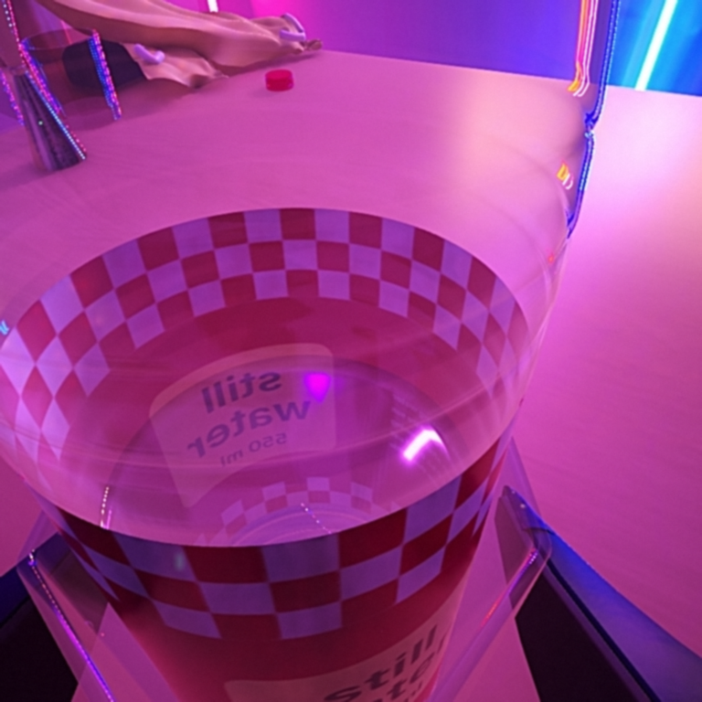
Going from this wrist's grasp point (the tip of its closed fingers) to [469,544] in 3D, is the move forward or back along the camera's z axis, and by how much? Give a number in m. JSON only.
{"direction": "back", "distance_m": 0.050}

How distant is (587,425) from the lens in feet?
0.755

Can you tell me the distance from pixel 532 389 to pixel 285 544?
0.227 meters

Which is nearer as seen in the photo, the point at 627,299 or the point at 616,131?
the point at 627,299

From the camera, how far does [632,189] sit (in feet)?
1.218

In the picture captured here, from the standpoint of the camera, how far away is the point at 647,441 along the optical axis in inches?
8.77

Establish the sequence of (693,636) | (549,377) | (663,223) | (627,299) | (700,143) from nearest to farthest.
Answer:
1. (693,636)
2. (549,377)
3. (627,299)
4. (663,223)
5. (700,143)

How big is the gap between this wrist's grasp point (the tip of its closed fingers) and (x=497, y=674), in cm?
10.9

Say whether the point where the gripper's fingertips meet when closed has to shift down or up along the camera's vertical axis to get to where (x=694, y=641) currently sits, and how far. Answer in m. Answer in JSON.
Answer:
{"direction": "down", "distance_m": 0.065}

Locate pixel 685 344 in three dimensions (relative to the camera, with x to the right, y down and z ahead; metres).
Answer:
(0.176, -0.004, 0.262)

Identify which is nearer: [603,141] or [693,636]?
[693,636]

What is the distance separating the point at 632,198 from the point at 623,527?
0.866 ft

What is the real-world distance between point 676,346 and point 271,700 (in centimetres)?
27.2

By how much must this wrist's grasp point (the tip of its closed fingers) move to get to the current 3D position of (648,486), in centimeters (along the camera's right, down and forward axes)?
(13.4, 2.4, 9.8)

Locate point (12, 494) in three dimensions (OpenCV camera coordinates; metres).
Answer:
(-0.149, 0.063, 0.219)

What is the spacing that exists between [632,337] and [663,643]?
0.756 ft

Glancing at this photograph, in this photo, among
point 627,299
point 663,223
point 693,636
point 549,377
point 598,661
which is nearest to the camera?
point 598,661

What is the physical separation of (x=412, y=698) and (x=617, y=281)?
280 mm

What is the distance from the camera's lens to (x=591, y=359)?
0.845 ft

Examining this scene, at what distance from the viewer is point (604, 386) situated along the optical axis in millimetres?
245

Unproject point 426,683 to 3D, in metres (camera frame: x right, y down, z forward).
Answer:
(0.013, 0.059, 0.088)

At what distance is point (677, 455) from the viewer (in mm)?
217

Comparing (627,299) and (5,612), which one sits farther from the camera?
(627,299)

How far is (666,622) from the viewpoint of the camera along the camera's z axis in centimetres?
17.3

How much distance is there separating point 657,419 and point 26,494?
0.286 metres

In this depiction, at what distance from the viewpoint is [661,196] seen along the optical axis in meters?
0.363

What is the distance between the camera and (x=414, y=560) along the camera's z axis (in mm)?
49
